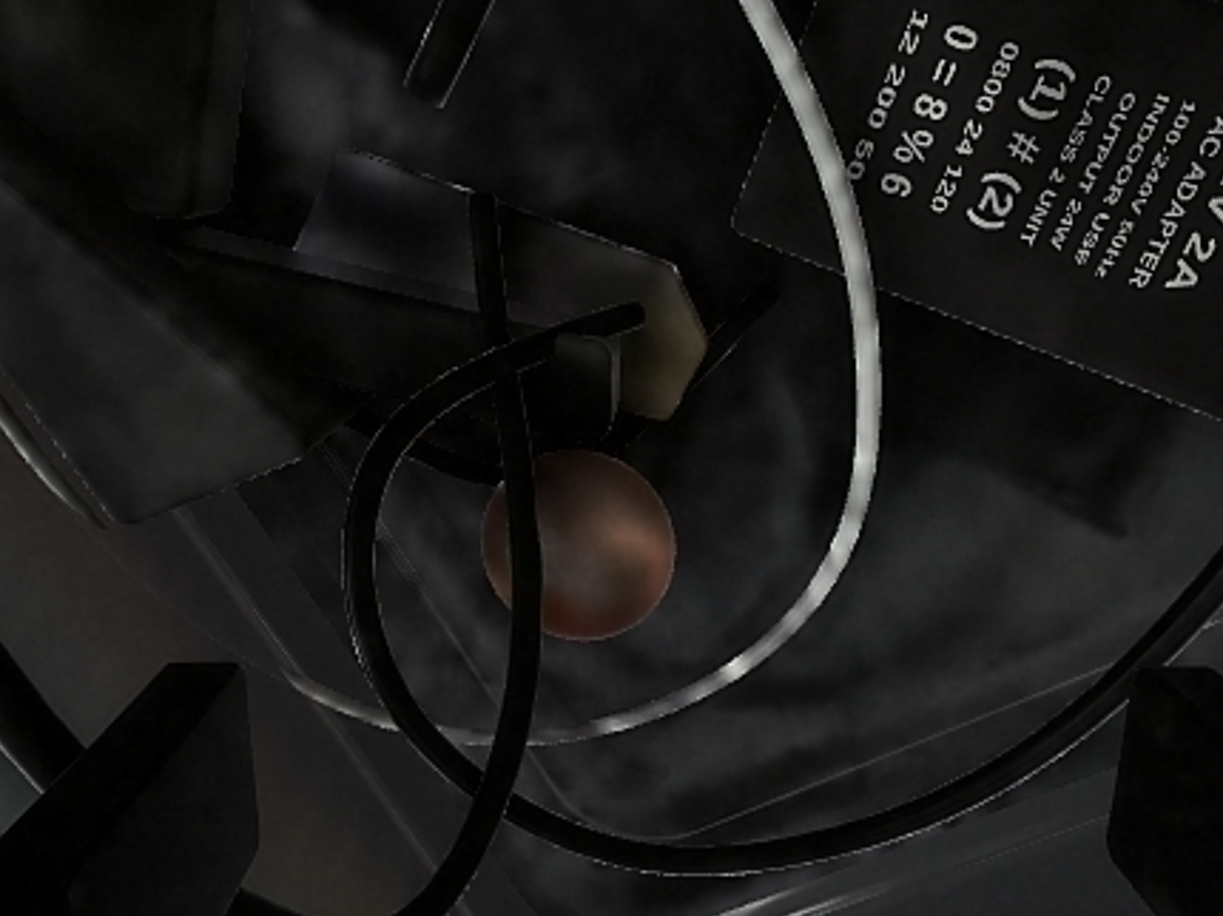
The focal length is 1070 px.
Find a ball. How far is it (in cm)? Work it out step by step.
Location: (581, 550)
Edges: (599, 452), (613, 637)
Span in the image = sqrt((613 - 599)^2 + (637 - 452)^2) = 186 px
Real span: about 3.1 cm
Depth = focal length * real span / span in the image = 1070 * 3.1 / 186 = 17.8 cm
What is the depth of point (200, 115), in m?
0.178
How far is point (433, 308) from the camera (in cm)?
18.0
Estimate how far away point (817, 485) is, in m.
0.208
